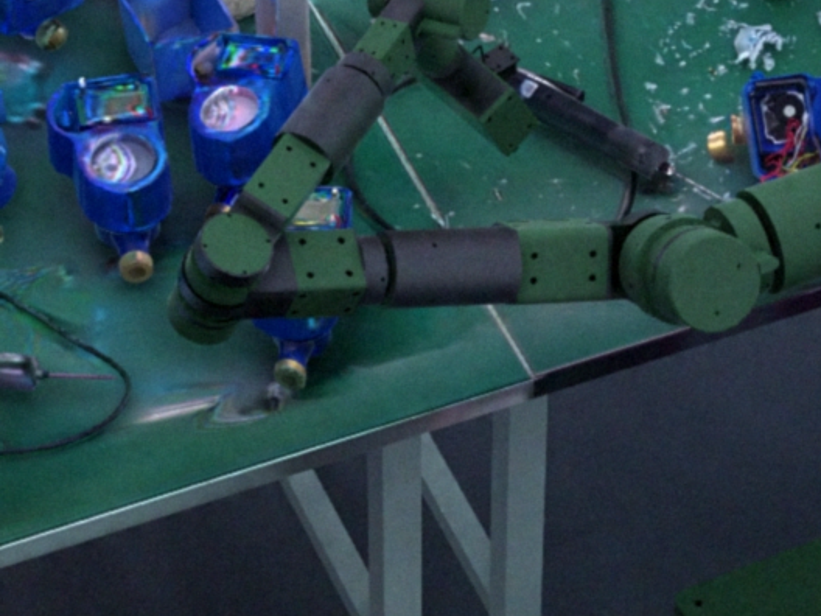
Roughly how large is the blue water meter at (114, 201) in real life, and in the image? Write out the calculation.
Physical span: about 19.6 cm
Edges: (97, 79), (126, 279)
Span in pixels = sqrt((126 - 97)^2 + (279 - 79)^2) = 202 px
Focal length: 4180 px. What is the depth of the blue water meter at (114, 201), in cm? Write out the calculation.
Depth = focal length * physical span / span in pixels = 4180 * 19.6 / 202 = 405.6 cm
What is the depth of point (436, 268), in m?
3.486
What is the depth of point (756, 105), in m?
3.904
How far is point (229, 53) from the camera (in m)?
3.889
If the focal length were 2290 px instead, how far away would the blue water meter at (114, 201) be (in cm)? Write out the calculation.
Depth = focal length * physical span / span in pixels = 2290 * 19.6 / 202 = 222.2 cm
